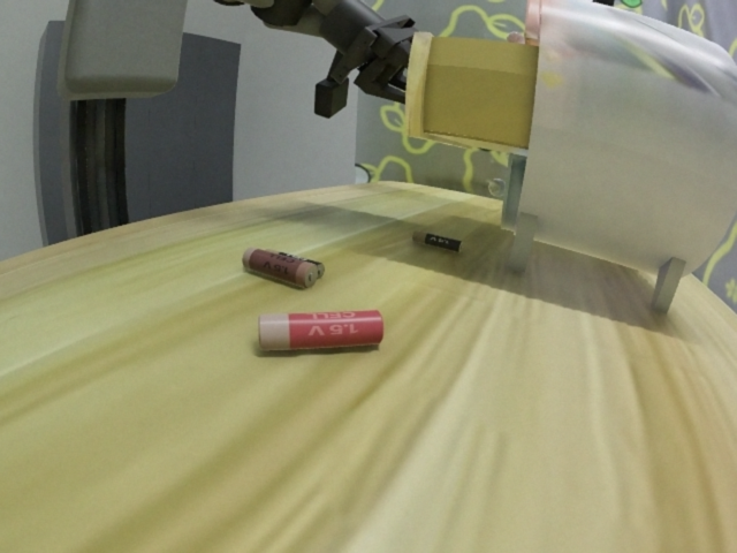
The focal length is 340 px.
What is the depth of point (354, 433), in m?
0.094
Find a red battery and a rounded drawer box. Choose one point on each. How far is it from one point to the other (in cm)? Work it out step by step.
Red battery: pixel (351, 334), depth ≈ 13.1 cm
Rounded drawer box: pixel (620, 85), depth ≈ 14.2 cm
Gap across the image ≈ 21.0 cm
Depth gap = 14.2 - 13.1 = 1.1 cm
Total distance = sqrt(gap across the image^2 + depth gap^2) = sqrt(21.0^2 + 1.1^2) = 21.0 cm
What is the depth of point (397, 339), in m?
0.147
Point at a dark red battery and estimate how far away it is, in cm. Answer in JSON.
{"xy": [257, 263], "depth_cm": 19.5}
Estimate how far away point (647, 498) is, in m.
0.063
